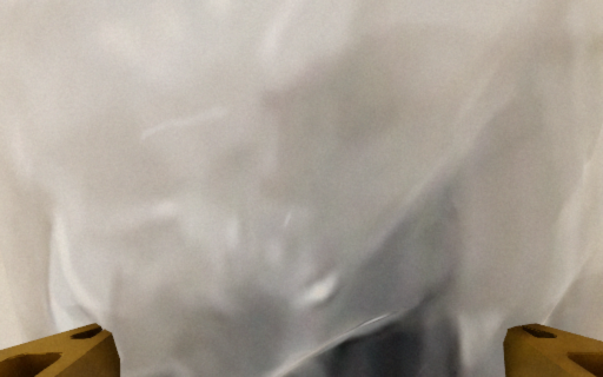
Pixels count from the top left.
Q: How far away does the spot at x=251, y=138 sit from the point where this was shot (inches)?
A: 3 inches
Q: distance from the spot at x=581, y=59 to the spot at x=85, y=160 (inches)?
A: 5 inches
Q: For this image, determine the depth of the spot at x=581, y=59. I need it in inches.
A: 4 inches
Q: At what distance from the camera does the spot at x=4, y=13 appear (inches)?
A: 4 inches
